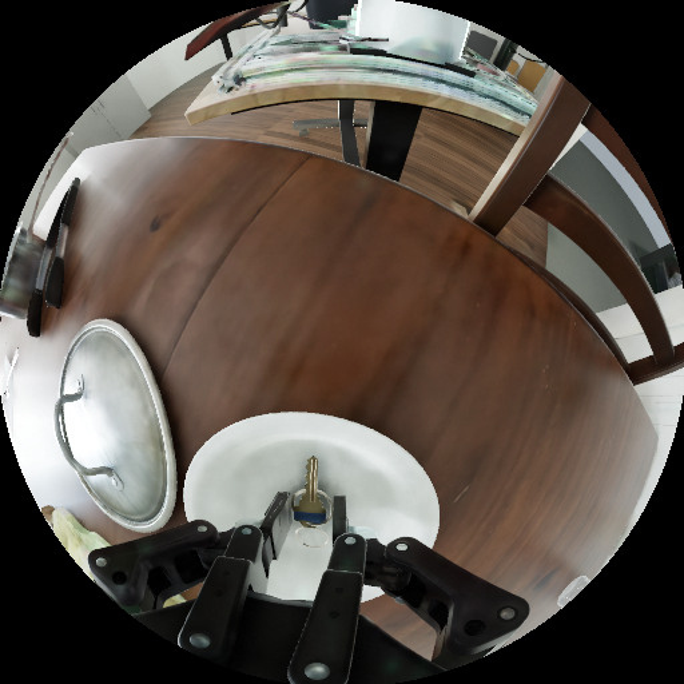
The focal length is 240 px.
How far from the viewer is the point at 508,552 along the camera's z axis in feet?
0.375

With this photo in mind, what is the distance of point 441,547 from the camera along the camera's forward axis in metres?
0.118

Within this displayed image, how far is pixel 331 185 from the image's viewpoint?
152 millimetres

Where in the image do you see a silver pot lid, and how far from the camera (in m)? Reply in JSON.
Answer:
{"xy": [131, 493], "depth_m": 0.108}

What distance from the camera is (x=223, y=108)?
0.569ft

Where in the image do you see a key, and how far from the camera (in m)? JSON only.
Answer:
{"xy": [315, 516], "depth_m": 0.107}

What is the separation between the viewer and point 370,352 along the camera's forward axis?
0.136 m

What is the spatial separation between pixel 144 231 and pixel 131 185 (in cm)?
11.1

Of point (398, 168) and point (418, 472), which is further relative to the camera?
point (398, 168)

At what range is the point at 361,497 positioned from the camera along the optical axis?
12.1cm

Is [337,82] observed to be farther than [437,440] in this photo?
Yes

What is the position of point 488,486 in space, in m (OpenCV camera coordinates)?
(0.104, 0.103, 0.125)

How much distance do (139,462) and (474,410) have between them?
238 millimetres

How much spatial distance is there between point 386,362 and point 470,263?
9.4 centimetres

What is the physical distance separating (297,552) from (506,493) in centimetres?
15.7

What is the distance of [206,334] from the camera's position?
136 millimetres

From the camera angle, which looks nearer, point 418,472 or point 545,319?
point 418,472

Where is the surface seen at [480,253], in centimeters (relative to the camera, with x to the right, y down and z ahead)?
(10.2, -6.5, 14.7)

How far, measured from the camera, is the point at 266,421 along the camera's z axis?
9.7cm
